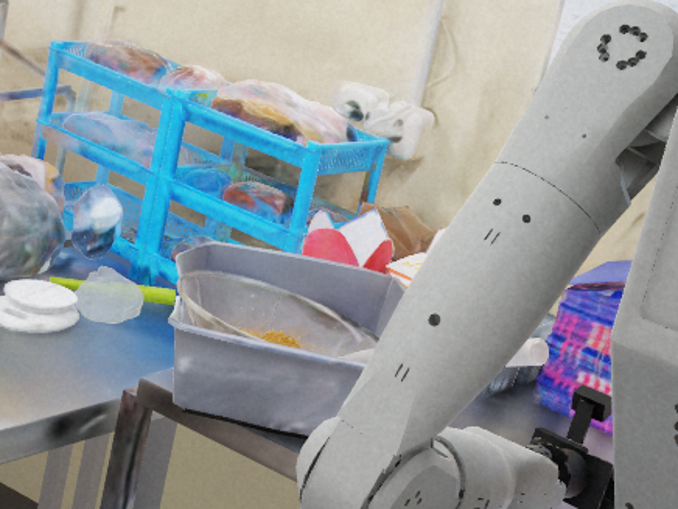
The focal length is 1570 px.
The white round stacked discs @ [41, 307] has a depth from the camera of 2.30 meters.
The wall socket @ [353, 100] has a depth from the camera of 2.53 meters.
Point [389, 391] has a depth from the camera of 1.30 meters.
